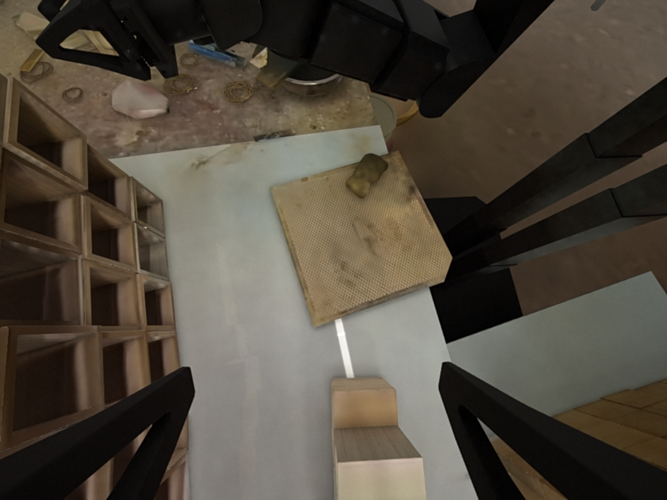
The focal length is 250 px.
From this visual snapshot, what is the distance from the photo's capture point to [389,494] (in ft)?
0.798

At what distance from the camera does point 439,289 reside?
3.088 ft

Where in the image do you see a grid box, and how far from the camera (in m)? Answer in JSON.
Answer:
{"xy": [70, 392], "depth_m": 0.249}

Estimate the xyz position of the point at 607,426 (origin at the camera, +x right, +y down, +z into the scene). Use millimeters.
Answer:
(608, 391, 552)

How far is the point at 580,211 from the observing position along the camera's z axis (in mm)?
387

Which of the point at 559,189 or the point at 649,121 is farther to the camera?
the point at 559,189

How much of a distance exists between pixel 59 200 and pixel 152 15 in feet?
0.806

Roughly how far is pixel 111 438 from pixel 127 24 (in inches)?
11.67

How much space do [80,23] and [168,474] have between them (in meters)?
0.510

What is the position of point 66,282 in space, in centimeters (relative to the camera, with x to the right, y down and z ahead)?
(-30.0, 3.6, 28.0)

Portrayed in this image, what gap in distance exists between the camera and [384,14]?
28.0cm

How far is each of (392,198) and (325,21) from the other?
320 mm

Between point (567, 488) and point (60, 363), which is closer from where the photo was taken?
point (567, 488)

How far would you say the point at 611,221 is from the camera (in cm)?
34.7

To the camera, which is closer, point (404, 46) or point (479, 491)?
point (479, 491)

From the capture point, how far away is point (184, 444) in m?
0.385

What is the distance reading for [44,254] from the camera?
0.261 metres

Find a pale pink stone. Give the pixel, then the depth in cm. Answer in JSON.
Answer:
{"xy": [132, 94], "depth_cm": 57.3}

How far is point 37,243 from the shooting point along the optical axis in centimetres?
24.8
